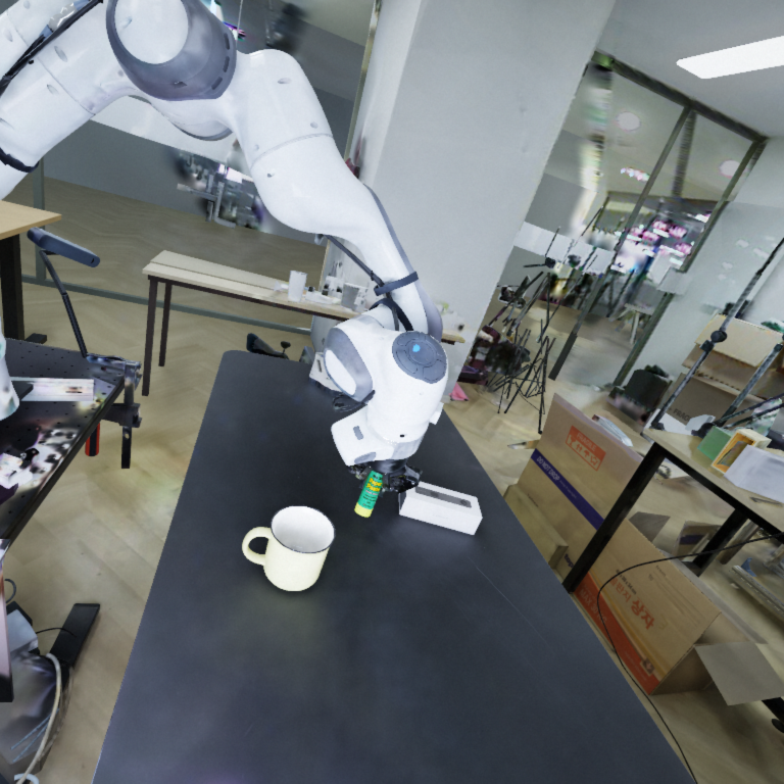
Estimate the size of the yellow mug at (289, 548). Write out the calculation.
Actual size ≈ 11.8 cm
Opposite edges: (265, 573), (324, 514)
Apparent size = √((324 − 265)² + (573 − 514)²) = 83 px
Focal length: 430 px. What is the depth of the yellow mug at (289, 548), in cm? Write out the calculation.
Depth = focal length × actual size / apparent size = 430 × 11.8 / 83 = 61.1 cm
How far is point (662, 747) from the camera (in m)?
0.569
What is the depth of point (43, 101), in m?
0.477
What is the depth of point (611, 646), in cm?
164.0
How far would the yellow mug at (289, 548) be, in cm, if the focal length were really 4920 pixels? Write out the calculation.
Depth = focal length × actual size / apparent size = 4920 × 11.8 / 83 = 699.5 cm
